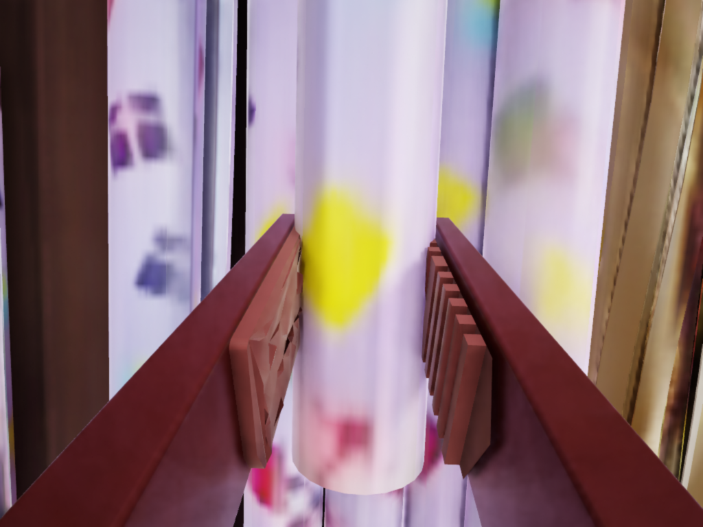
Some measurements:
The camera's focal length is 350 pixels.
Operator: Report the depth value at the brown strip at pixel 693,113. Tell me briefly.
Robot: Roughly 0.118 m from the viewpoint.
Operator: What depth would a depth sensor at the camera report for the floral lilac roll at pixel 359,114? Tell me briefly.
Robot: Close to 0.058 m.
Operator: Do you think the surface at 382,345 or the surface at 222,438 is closer to the camera? Tell me briefly.
Robot: Going with the surface at 222,438.
